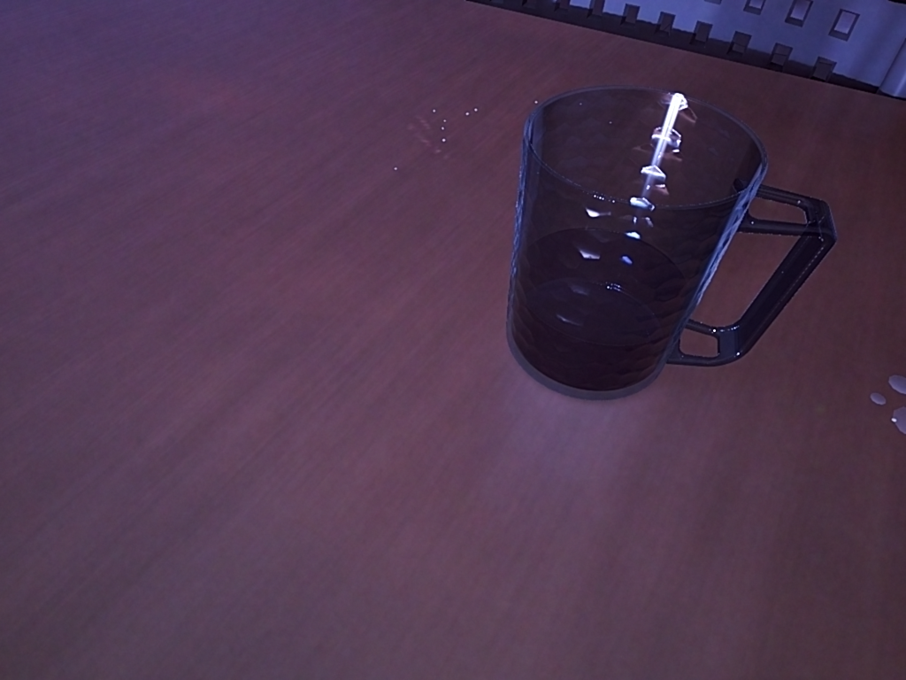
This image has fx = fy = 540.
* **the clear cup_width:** 10.1 cm
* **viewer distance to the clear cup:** 23.0 cm
